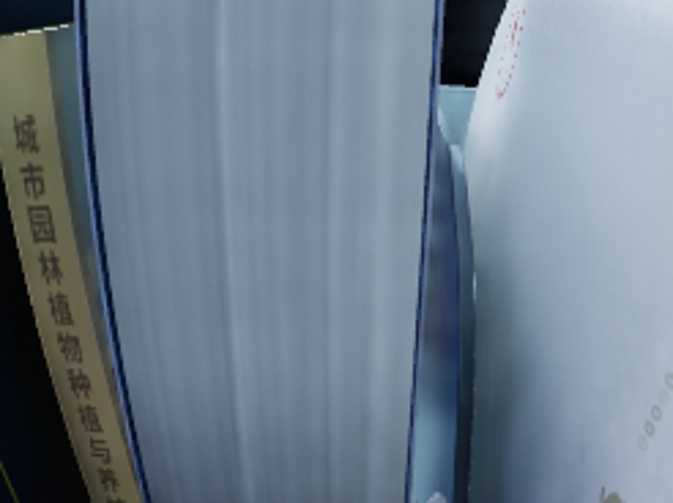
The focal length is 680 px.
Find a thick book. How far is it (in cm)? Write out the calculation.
Position in the image: (302, 367)
Edge pixels: (101, 286), (426, 301)
Span in the image = √((426 - 101)² + (301 - 286)²) = 325 px
Real span ≈ 1.7 cm
Depth = focal length · real span / span in the image = 680 · 1.7 / 325 = 3.6 cm
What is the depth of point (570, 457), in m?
0.109
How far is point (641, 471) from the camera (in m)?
0.087
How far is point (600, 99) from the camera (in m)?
0.104
